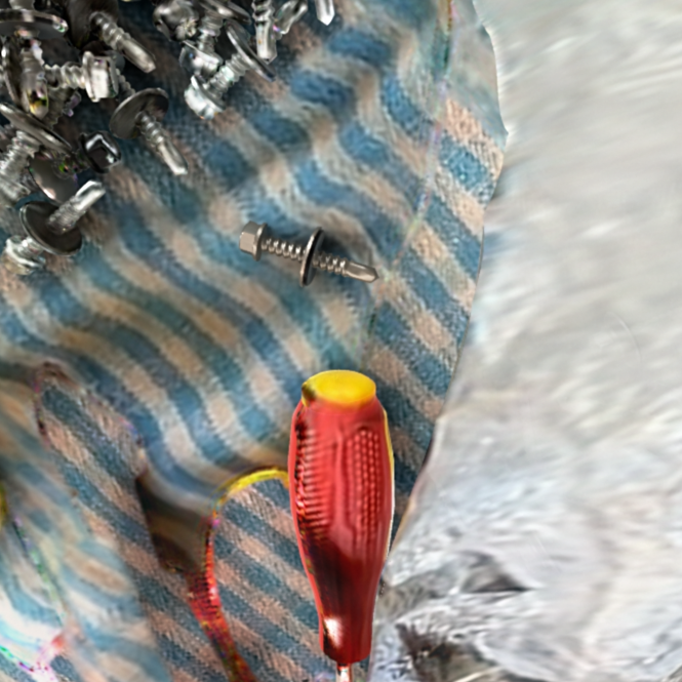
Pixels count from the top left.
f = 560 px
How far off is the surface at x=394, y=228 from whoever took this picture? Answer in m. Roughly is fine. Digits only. 0.13
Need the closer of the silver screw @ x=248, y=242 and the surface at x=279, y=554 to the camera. silver screw @ x=248, y=242
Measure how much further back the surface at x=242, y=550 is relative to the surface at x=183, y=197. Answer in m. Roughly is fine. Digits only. 0.03
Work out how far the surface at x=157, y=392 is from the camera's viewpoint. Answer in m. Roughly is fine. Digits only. 0.14
